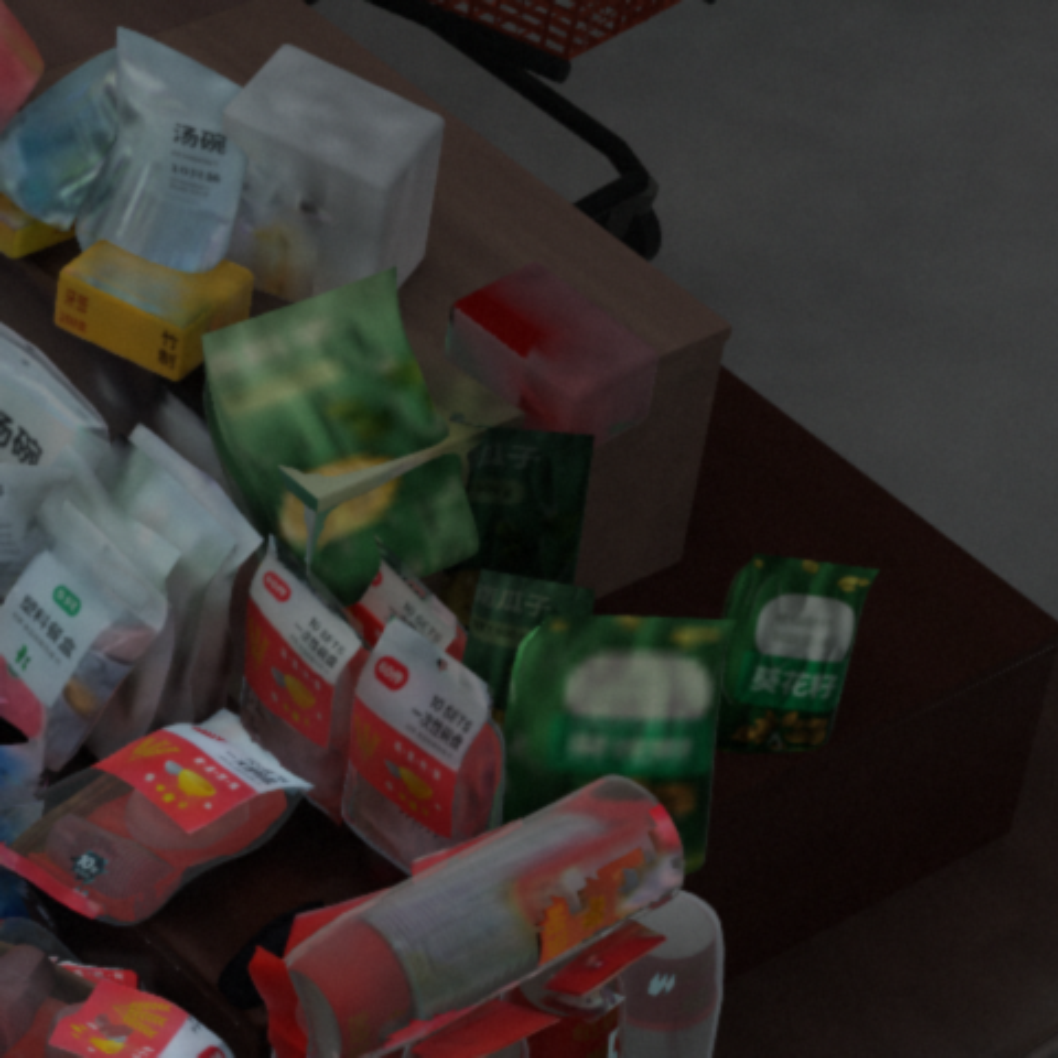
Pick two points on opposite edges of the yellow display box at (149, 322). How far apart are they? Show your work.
True size ≈ 9.7 cm
Opposite edges: (143, 366), (158, 264)
Apparent size = √((158 - 143)² + (366 - 264)²) = 103 px
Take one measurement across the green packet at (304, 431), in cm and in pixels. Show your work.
True size ≈ 20.1 cm
Opposite edges: (218, 462), (427, 388)
Apparent size = √((427 - 218)² + (462 - 388)²) = 222 px
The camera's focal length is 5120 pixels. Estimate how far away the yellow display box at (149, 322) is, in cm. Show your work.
Depth = focal length × true size / apparent size = 5120 × 9.7 / 103 = 482.2 cm
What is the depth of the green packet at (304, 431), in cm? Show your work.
Depth = focal length × true size / apparent size = 5120 × 20.1 / 222 = 463.6 cm
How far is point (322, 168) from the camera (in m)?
4.68
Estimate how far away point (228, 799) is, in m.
4.54
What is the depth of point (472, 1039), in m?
4.29
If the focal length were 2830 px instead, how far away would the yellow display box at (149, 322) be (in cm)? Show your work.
Depth = focal length × true size / apparent size = 2830 × 9.7 / 103 = 266.5 cm
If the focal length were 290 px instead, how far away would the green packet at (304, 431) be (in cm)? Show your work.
Depth = focal length × true size / apparent size = 290 × 20.1 / 222 = 26.3 cm
